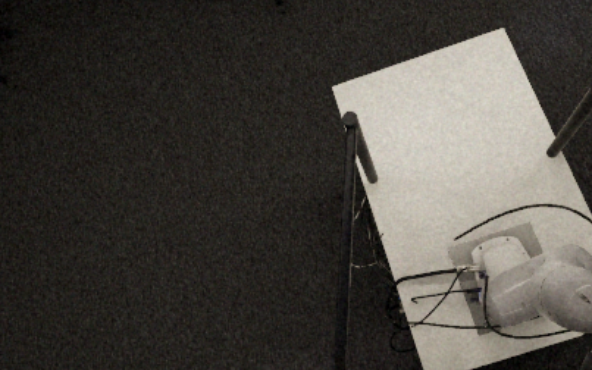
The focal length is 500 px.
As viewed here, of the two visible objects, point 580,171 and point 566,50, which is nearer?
point 580,171

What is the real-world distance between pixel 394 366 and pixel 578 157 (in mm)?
1226

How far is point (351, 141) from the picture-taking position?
3.644 feet

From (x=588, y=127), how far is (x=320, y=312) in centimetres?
147.3

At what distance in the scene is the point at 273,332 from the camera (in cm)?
229.2

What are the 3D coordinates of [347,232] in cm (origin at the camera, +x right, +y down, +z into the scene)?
(11.0, 10.0, 106.1)

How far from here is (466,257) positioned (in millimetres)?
1430

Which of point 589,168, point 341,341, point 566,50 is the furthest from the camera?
point 566,50

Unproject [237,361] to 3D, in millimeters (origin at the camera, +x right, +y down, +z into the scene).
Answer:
(-254, 784, 2302)

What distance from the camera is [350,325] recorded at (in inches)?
87.19

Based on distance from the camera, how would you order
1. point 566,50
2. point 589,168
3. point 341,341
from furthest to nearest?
point 566,50
point 589,168
point 341,341

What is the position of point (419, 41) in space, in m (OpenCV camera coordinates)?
(0.627, -0.727, 2.482)

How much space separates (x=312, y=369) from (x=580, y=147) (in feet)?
5.079

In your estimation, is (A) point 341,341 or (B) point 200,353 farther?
(B) point 200,353

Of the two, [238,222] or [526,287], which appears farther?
[238,222]

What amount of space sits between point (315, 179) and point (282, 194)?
0.563 ft

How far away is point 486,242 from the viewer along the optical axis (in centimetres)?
140.4

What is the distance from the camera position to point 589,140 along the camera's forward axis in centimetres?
215.4

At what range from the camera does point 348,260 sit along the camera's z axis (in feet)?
3.437

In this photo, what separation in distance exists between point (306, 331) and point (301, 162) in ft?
2.579

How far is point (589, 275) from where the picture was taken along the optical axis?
786 mm

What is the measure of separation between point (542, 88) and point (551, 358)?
1.203 metres

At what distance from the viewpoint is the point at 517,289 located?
1012mm
